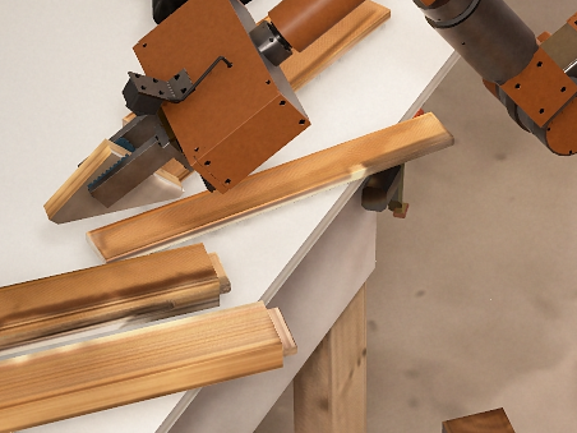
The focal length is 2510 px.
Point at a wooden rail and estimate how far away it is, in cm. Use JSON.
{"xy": [114, 382], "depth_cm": 184.6}
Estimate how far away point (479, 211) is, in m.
3.380
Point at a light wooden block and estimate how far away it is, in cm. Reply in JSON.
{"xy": [70, 202], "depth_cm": 193.8}
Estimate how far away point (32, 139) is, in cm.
209.7
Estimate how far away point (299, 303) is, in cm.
226.2
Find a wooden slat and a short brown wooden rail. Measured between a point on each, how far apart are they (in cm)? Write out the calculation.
Wooden slat: at (180, 215), depth ≈ 201.5 cm
Short brown wooden rail: at (78, 308), depth ≈ 190.2 cm
Gap across the image ≈ 9.3 cm
Depth gap = 201.5 - 190.2 = 11.3 cm
Distance = √(gap across the image² + depth gap²) = √(9.3² + 11.3²) = 14.6 cm
